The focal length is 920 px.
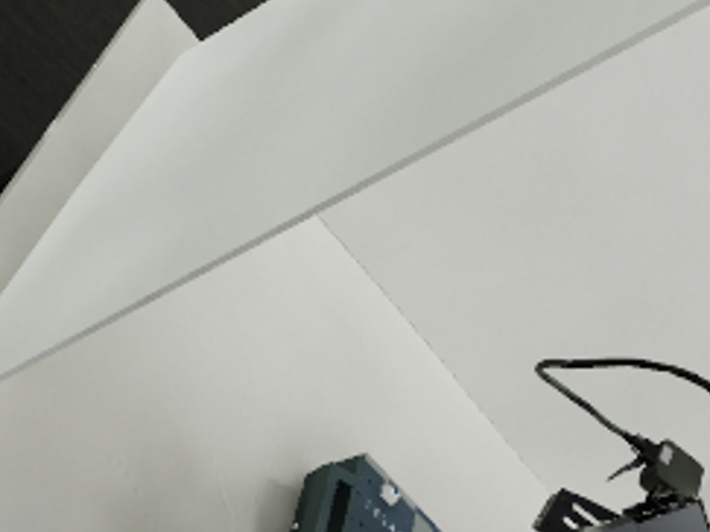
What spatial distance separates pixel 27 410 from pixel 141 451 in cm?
11.8

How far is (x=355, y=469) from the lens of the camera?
0.973 m

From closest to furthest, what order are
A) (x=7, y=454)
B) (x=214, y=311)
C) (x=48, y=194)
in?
(x=7, y=454), (x=48, y=194), (x=214, y=311)

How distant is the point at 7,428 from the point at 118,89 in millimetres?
436

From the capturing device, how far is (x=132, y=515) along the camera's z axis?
81.2 cm

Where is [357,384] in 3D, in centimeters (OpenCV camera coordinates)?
(0.5, 15.5, 120.1)

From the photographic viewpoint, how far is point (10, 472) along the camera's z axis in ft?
2.409

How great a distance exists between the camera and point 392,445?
1.210 meters

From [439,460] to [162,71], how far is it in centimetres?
63.2

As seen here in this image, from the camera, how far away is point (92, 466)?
80.0 cm

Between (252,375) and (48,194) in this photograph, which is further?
(252,375)

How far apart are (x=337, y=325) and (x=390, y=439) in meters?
0.166

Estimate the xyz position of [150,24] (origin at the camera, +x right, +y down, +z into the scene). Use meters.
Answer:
(-0.239, -0.283, 1.149)

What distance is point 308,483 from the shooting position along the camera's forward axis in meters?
1.006

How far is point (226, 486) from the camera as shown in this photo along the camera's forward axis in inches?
36.27

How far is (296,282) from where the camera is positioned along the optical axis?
1181 millimetres

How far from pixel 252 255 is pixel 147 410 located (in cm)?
29.6

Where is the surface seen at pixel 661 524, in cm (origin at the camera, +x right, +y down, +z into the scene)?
(13.3, 11.2, 38.2)

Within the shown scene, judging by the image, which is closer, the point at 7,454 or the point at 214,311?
the point at 7,454

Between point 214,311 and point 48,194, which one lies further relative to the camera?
point 214,311

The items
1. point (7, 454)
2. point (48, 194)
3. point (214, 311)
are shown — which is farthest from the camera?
point (214, 311)

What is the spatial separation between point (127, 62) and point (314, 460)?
0.493 metres

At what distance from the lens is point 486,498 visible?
1369 millimetres
